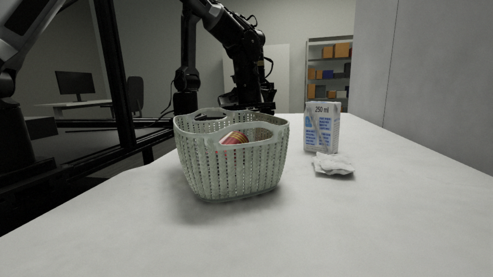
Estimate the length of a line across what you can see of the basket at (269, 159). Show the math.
Physical size ≈ 14.0 cm
Edges: (179, 157), (286, 149)
Size in pixels = √((286 − 179)² + (157 − 149)²) = 107 px
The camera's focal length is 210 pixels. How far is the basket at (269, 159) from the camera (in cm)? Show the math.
Depth = focal length × physical size / size in pixels = 210 × 14.0 / 107 = 27.5 cm
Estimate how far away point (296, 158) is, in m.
0.43
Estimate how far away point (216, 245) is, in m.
0.20
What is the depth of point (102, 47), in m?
0.54
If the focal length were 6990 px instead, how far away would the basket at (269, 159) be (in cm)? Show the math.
Depth = focal length × physical size / size in pixels = 6990 × 14.0 / 107 = 914.6 cm
